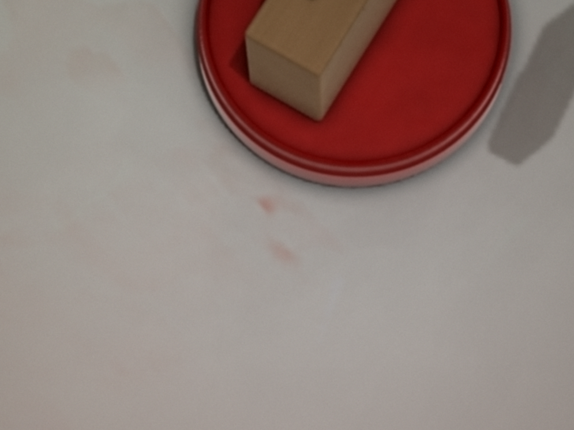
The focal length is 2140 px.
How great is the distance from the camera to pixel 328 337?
43.4cm

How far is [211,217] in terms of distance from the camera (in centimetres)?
44.1

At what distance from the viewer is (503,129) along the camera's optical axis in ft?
1.46

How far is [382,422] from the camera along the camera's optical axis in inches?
16.93

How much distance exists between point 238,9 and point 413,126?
44mm

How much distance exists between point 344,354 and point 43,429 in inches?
2.46

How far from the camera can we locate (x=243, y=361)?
1.422ft

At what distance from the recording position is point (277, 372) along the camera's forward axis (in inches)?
17.04

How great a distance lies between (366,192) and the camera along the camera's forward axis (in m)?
0.44

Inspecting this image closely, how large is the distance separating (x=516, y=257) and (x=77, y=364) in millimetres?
92

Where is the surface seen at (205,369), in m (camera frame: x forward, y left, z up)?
(0.433, 0.017, -0.031)

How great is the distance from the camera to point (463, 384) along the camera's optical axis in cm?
43.2

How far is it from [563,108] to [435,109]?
31mm

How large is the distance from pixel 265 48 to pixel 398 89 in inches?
1.55

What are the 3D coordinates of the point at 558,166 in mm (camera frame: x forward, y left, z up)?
(443, -56, 10)

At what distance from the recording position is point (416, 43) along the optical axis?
43.7cm

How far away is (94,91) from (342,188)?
5.6cm

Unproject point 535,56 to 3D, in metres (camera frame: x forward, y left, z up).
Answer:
(0.450, -0.052, 0.033)
